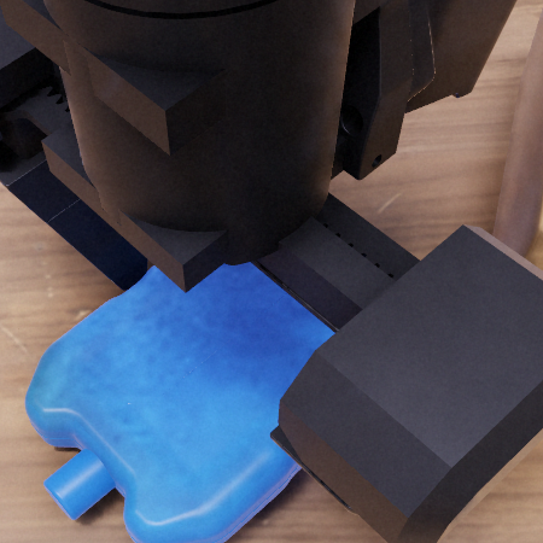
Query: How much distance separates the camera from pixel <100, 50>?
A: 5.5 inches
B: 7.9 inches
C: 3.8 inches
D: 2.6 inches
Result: A
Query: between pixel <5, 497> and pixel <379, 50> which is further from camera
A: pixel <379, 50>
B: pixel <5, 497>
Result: B
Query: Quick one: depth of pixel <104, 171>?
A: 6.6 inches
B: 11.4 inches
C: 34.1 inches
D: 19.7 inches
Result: A
